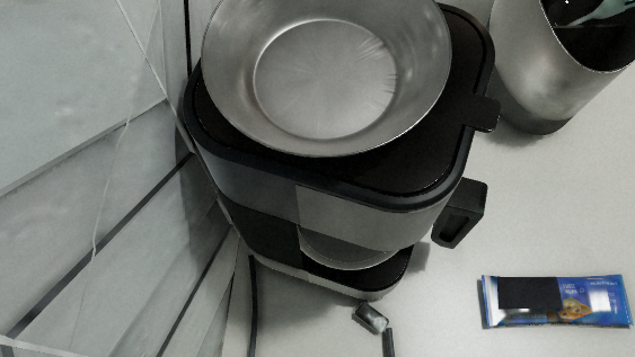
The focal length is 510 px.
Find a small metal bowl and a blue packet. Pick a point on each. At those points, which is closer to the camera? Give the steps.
Small metal bowl: pixel (281, 42), depth ≈ 31.0 cm
Blue packet: pixel (543, 300), depth ≈ 48.6 cm
Compare the depths: 31.0 < 48.6
Closer: small metal bowl
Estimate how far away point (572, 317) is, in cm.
48.1
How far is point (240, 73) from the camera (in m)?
0.296
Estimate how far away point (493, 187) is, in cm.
54.3
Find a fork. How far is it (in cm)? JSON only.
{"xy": [619, 0], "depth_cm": 45.4}
